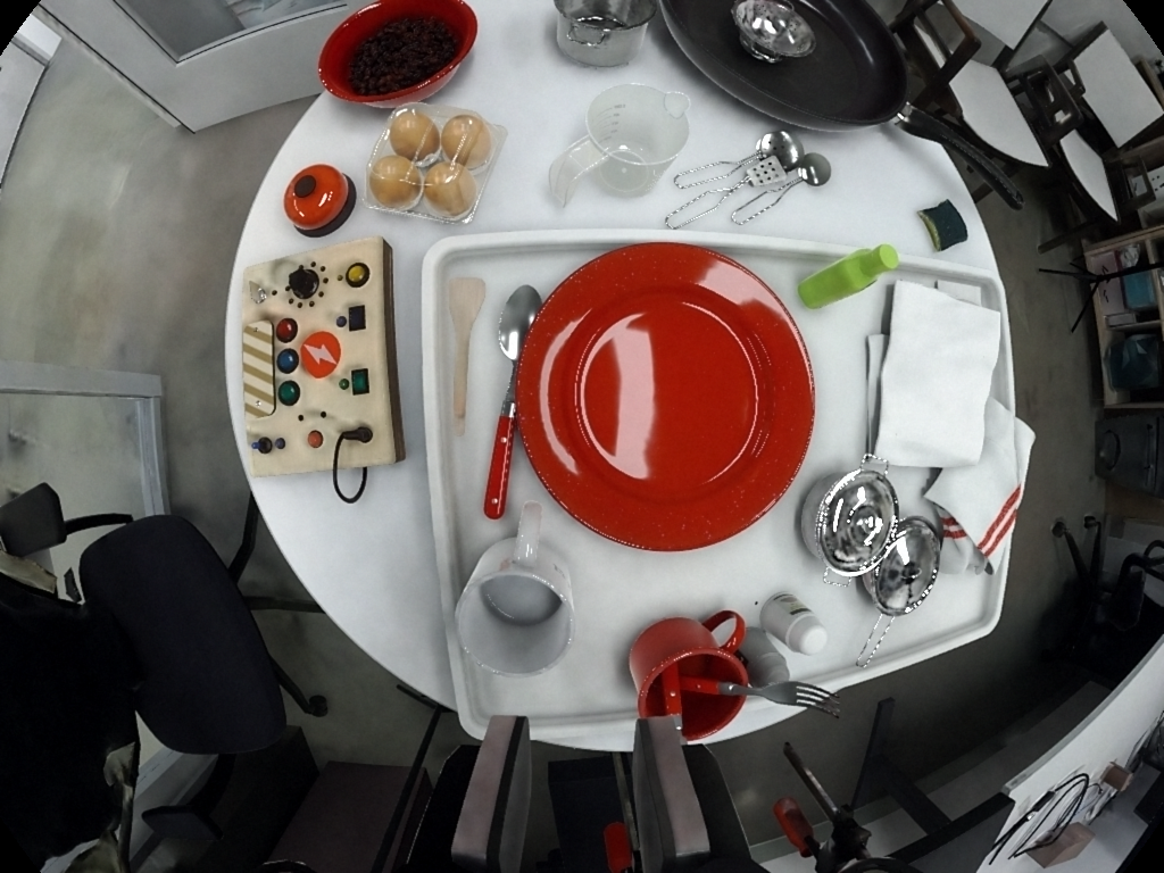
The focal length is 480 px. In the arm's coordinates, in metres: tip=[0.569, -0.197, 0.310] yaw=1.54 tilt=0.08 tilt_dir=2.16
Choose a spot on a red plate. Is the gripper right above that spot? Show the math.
Red plate: pixel (620, 423)
Going straight down, the gripper lands at: (557, 499)
Error right in the image: about 0.052 m
Error up in the image: about 0.063 m
Image right, in the arm's axes = (cos(yaw), sin(yaw)) = (cos(1.54), sin(1.54)) = (0.031, 1.000)
Image up, in the arm's axes = (-sin(yaw), cos(yaw)) = (-1.000, 0.031)
Move = error right * image right + error up * image up = 0.052 * (0.031, 1.000) + 0.063 * (-1.000, 0.031) = (-0.061, 0.054) m
New position = tip + move = (0.569, -0.197) + (-0.061, 0.054) = (0.508, -0.143) m
Distance to move = sqrt((-0.061)^2 + 0.054^2) = 0.081 m
Lined up (within 0.02 m)? 0.081 >= 0.02, so no
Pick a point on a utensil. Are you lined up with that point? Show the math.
Utensil: pixel (528, 299)
Going straight down, the gripper lands at: (557, 499)
Error right in the image: about -0.024 m
Error up in the image: about 0.162 m
Image right, in the arm's axes = (cos(yaw), sin(yaw)) = (cos(1.54), sin(1.54)) = (0.031, 1.000)
Image up, in the arm's axes = (-sin(yaw), cos(yaw)) = (-1.000, 0.031)
Move = error right * image right + error up * image up = -0.024 * (0.031, 1.000) + 0.162 * (-1.000, 0.031) = (-0.163, -0.019) m
New position = tip + move = (0.569, -0.197) + (-0.163, -0.019) = (0.406, -0.216) m
Distance to move = sqrt((-0.163)^2 + (-0.019)^2) = 0.164 m
Lined up (within 0.02 m)? 0.164 >= 0.02, so no
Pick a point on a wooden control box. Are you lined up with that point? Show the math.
Wooden control box: pixel (335, 340)
Going straight down, the gripper lands at: (557, 499)
Error right in the image: about -0.186 m
Error up in the image: about 0.133 m
Image right, in the arm's axes = (cos(yaw), sin(yaw)) = (cos(1.54), sin(1.54)) = (0.031, 1.000)
Image up, in the arm's axes = (-sin(yaw), cos(yaw)) = (-1.000, 0.031)
Move = error right * image right + error up * image up = -0.186 * (0.031, 1.000) + 0.133 * (-1.000, 0.031) = (-0.139, -0.182) m
New position = tip + move = (0.569, -0.197) + (-0.139, -0.182) = (0.430, -0.379) m
Distance to move = sqrt((-0.139)^2 + (-0.182)^2) = 0.229 m
Lined up (within 0.02 m)? 0.229 >= 0.02, so no
